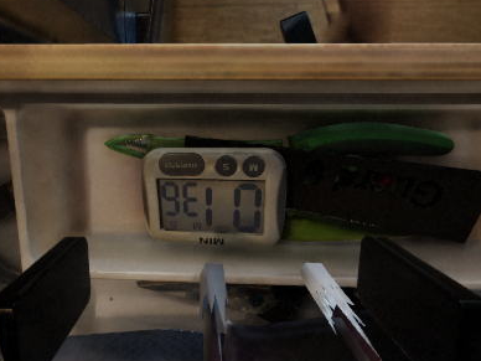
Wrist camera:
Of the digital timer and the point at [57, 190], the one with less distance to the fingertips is the digital timer.
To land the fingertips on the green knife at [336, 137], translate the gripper 0.07 metres right, 0.04 metres up and 0.08 metres forward.
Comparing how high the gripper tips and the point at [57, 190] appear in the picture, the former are lower.
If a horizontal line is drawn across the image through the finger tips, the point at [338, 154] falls above it.
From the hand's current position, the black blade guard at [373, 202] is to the right.
